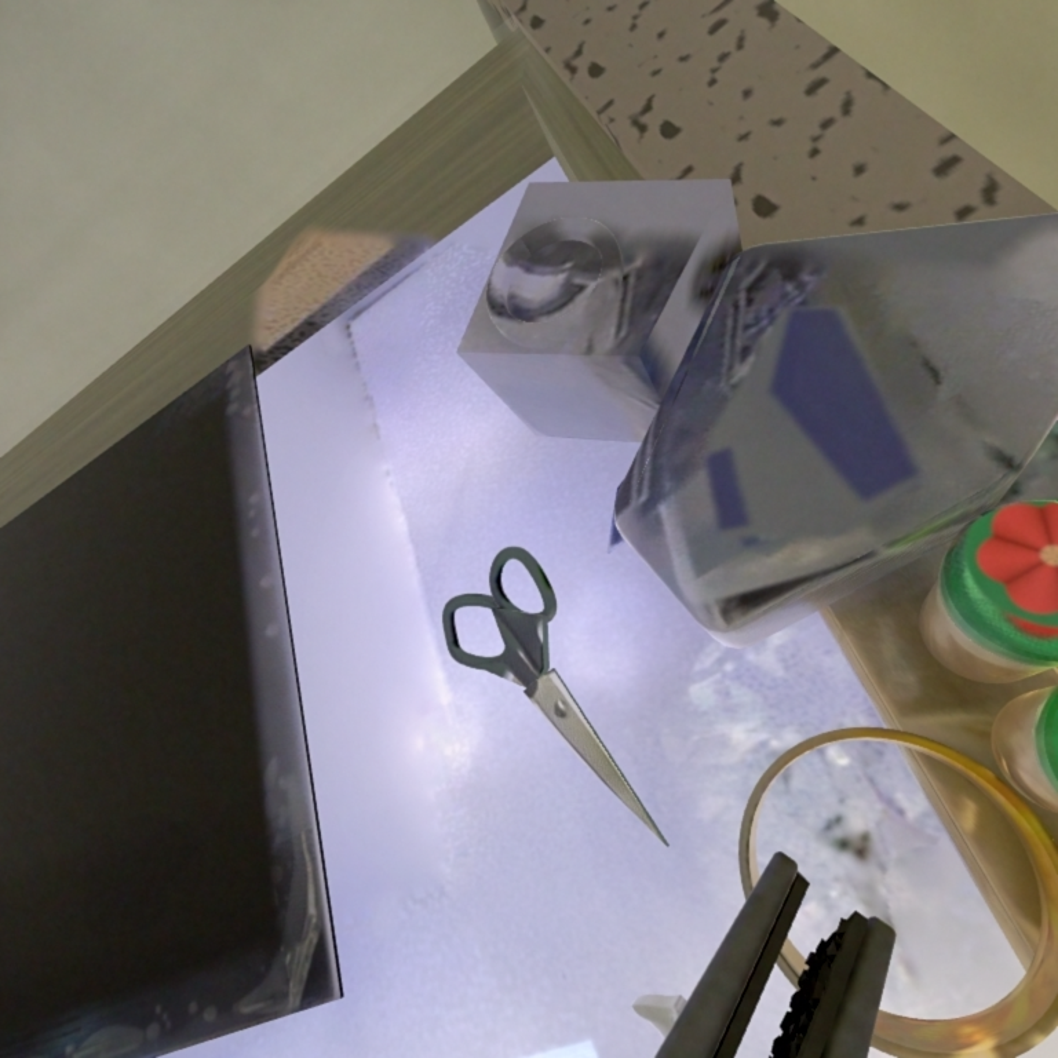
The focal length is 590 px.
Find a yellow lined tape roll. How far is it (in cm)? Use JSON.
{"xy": [1003, 1020], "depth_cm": 16.1}
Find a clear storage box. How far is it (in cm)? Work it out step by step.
Pixel: (880, 371)
Endpoints: (817, 238), (854, 592)
Span in the image = √((854 − 817)² + (592 − 238)²) = 356 px
Actual span ≈ 12.7 cm
Depth = focal length × actual span ÷ span in the image = 590 × 12.7 ÷ 356 = 21.0 cm
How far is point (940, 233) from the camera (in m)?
0.196
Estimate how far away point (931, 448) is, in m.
0.179
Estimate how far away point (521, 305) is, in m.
0.229
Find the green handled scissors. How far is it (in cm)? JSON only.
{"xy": [525, 660], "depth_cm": 25.4}
